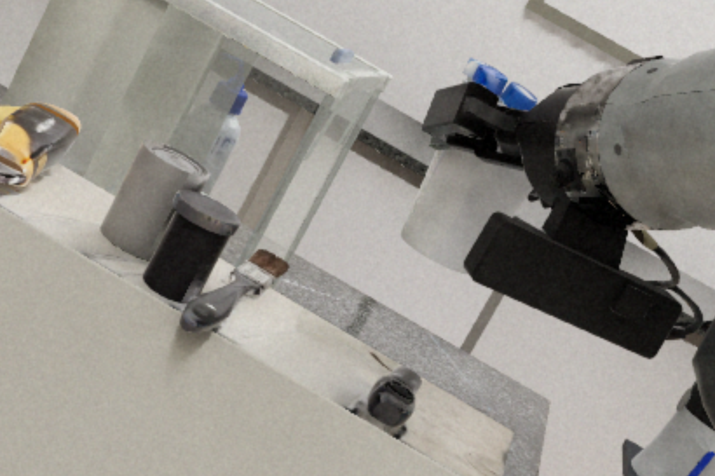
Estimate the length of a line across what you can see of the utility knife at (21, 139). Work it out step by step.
Actual size ≈ 3.8 cm
Edges: (0, 124), (55, 163)
Apparent size = √((55 - 0)² + (163 - 124)²) = 67 px
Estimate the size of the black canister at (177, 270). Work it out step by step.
Actual size ≈ 4.4 cm
Edges: (164, 297), (201, 227)
Apparent size = √((201 - 164)² + (297 - 227)²) = 79 px
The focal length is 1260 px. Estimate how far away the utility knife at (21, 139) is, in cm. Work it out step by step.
Depth = focal length · actual size / apparent size = 1260 · 3.8 / 67 = 71.5 cm
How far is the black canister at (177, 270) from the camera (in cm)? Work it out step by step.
Depth = focal length · actual size / apparent size = 1260 · 4.4 / 79 = 70.2 cm
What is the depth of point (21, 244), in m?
0.67
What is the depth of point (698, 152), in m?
0.55
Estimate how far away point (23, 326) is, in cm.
67.9
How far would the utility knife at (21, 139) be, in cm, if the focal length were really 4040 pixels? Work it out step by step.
Depth = focal length · actual size / apparent size = 4040 · 3.8 / 67 = 229.1 cm
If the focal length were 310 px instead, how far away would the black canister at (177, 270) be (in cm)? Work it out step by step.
Depth = focal length · actual size / apparent size = 310 · 4.4 / 79 = 17.3 cm
